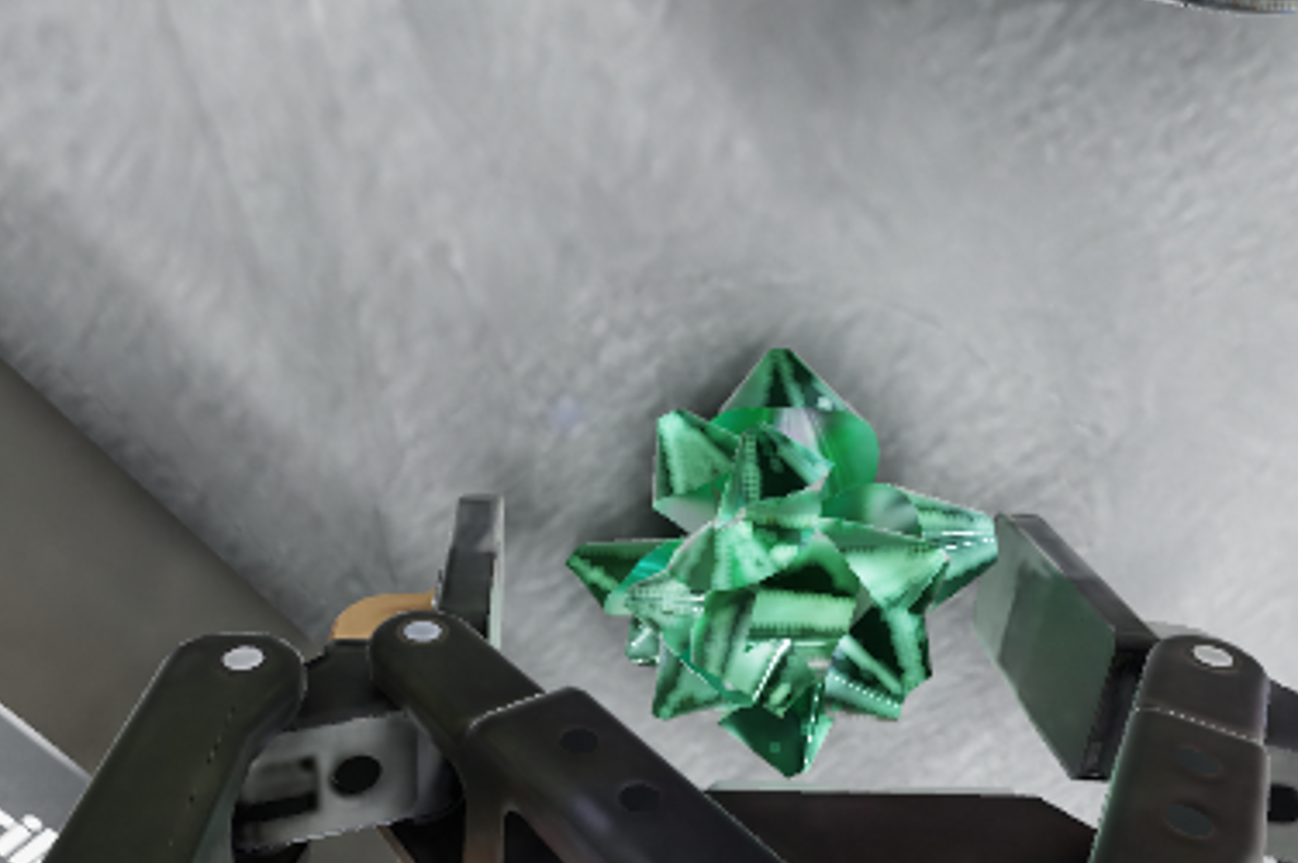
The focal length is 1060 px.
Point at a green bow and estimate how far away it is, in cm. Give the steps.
Location: (795, 471)
Edge pixels: (652, 717), (879, 450)
Apparent size = √((879 - 652)² + (717 - 450)²) = 350 px
True size ≈ 5.5 cm
Distance from the camera = focal length × true size / apparent size = 1060 × 5.5 / 350 = 16.7 cm
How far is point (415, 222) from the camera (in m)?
0.16
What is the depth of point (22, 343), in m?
0.17
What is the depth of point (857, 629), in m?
0.15
